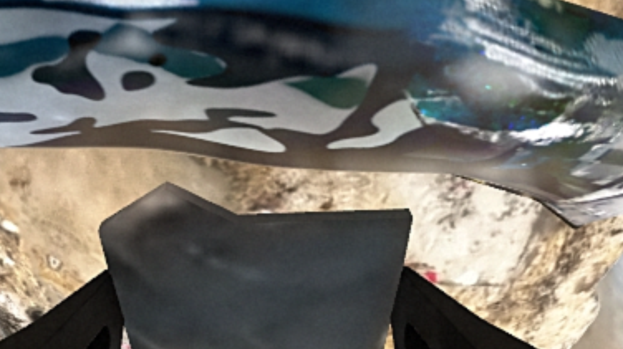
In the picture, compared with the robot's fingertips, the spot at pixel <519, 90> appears higher.
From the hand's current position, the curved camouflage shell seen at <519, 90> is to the right.
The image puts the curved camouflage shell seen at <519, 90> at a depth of 0.12 meters.
